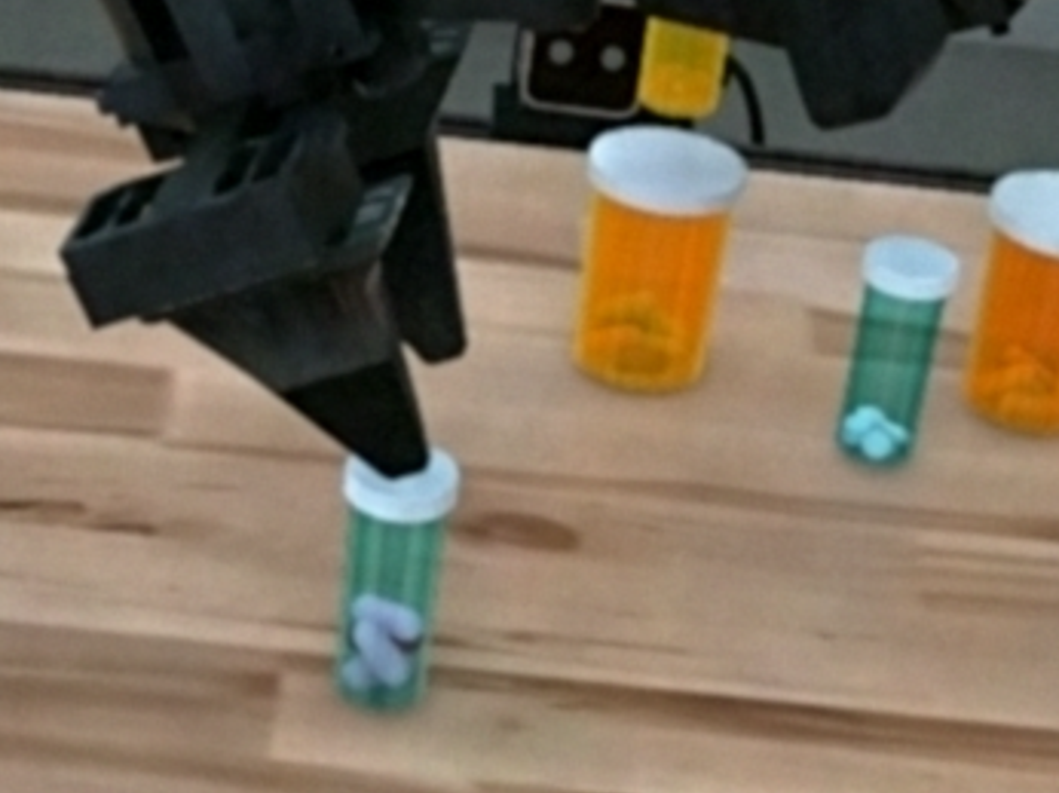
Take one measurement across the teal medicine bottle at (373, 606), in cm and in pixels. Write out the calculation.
Real size: about 2.2 cm
Opposite edges: (340, 603), (434, 612)
Apparent size = sqrt((434 - 340)^2 + (612 - 603)^2) = 94 px
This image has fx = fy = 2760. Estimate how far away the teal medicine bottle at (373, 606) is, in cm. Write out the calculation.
Depth = focal length * real size / apparent size = 2760 * 2.2 / 94 = 64.6 cm
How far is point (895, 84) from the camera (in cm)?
65.5
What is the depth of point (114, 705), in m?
0.652
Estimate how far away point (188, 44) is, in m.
0.568
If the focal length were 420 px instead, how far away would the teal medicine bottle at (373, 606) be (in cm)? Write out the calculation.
Depth = focal length * real size / apparent size = 420 * 2.2 / 94 = 9.8 cm
